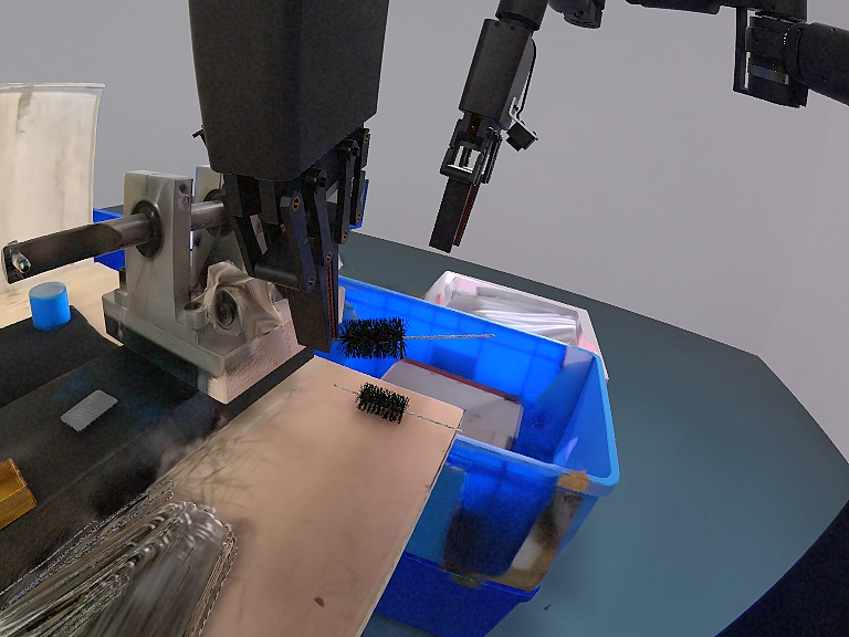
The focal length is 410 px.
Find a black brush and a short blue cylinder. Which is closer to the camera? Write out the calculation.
Black brush: pixel (348, 337), depth ≈ 24.8 cm
Short blue cylinder: pixel (48, 311), depth ≈ 30.5 cm
Compare the depths: 24.8 < 30.5
Closer to the camera: black brush
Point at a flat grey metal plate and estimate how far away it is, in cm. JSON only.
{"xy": [90, 411], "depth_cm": 19.2}
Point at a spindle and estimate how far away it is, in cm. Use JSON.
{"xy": [18, 259], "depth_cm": 12.7}
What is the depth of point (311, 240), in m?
0.20
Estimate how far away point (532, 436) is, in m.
0.89
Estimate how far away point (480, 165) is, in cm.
35.1
